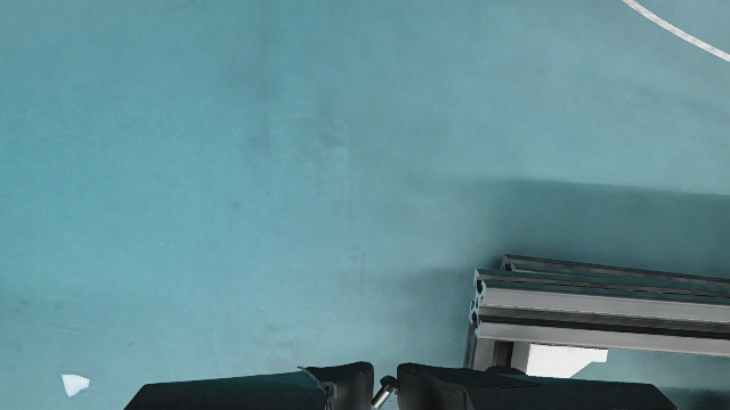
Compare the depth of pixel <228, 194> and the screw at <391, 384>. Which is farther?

Pixel <228, 194>

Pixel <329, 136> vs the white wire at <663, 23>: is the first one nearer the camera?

Nope

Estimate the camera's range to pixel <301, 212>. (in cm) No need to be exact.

26 cm

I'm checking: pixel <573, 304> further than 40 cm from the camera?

Nope

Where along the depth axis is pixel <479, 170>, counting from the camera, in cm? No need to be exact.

26 cm

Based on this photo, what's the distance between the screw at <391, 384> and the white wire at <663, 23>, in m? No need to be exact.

0.14 m

